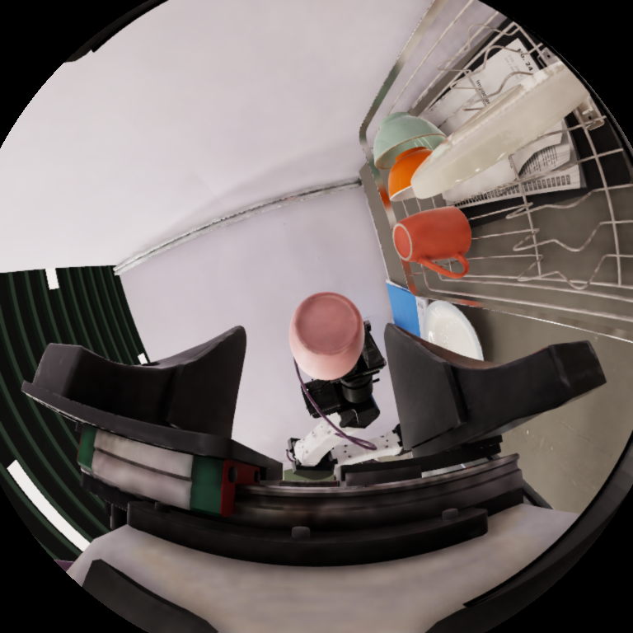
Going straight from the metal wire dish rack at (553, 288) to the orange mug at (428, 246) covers 17.8 cm.
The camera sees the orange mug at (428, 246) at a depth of 30.8 cm.
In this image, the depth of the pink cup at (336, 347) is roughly 18.0 cm.
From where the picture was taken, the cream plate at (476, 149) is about 8.7 cm away.
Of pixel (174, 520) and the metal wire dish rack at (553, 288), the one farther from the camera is the metal wire dish rack at (553, 288).
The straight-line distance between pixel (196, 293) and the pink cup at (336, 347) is 73.7 cm.
